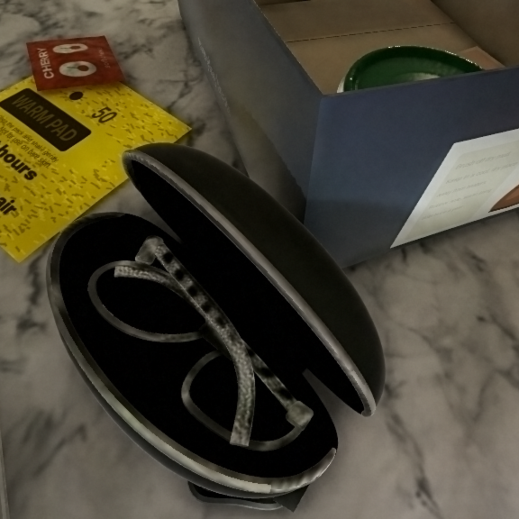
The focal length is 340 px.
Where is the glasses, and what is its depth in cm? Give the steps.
Location: (125, 301)
Endpoints: (117, 261), (280, 447)
Size in the image = √((280 - 117)² + (447 - 261)²) = 247 px
Physical size ≈ 11.5 cm
Distance from the camera = focal length · physical size / size in the image = 340 · 11.5 / 247 = 15.8 cm
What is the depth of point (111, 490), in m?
0.144
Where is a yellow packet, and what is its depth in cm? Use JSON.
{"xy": [21, 140], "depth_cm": 23.1}
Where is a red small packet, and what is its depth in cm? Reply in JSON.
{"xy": [93, 64], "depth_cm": 26.6}
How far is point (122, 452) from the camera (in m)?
0.151
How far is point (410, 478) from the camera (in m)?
0.153
